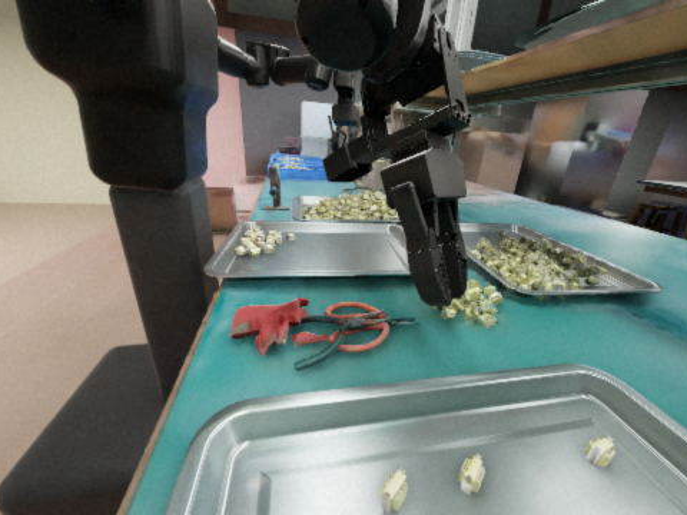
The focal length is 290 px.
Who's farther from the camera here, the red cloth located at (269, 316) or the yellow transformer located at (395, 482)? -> the red cloth
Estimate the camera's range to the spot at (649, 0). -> approx. 280 millimetres
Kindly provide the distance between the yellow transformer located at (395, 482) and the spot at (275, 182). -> approx. 769 millimetres
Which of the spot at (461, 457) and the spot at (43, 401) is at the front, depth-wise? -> the spot at (461, 457)
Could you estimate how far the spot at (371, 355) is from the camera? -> approx. 315 millimetres
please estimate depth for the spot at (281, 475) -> approx. 201 millimetres
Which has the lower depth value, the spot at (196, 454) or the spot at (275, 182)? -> the spot at (196, 454)
